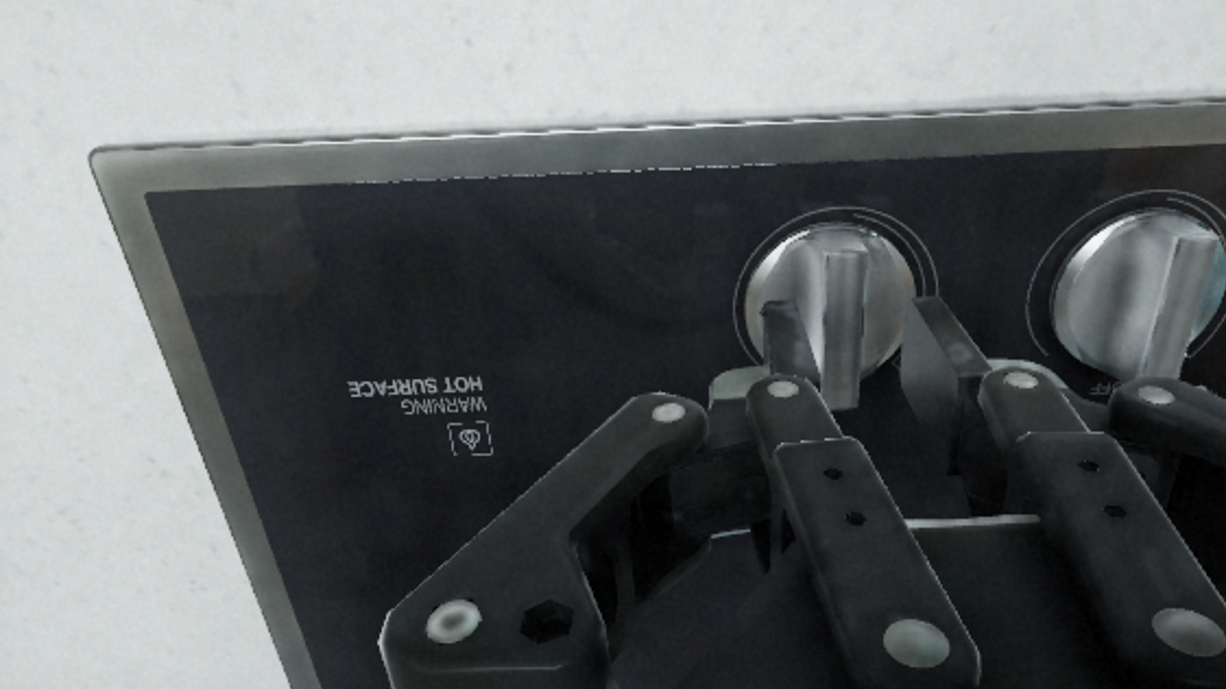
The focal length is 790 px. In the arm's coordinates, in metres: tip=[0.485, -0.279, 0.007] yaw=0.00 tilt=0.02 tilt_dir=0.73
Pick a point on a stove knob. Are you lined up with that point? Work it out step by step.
Stove knob: at (1142, 260)
Where the gripper would land: (842, 328)
Error right in the picture ~ 0.070 m
Error up in the picture ~ 0.009 m
Picture right, in the arm's axes = (cos(yaw), sin(yaw)) = (cos(0.00), sin(0.00)) = (1.000, 0.000)
Picture up, in the arm's axes = (-sin(yaw), cos(yaw)) = (0.000, 1.000)
Move = error right * picture right + error up * picture up = 0.070 * (1.000, 0.000) + 0.009 * (0.000, 1.000) = (0.070, 0.009) m
New position = tip + move = (0.485, -0.279) + (0.070, 0.009) = (0.555, -0.270) m
Length of the move = sqrt(0.070**2 + 0.009**2) = 0.071 m
Lined up (within 0.02 m)? 0.071 >= 0.02, so no
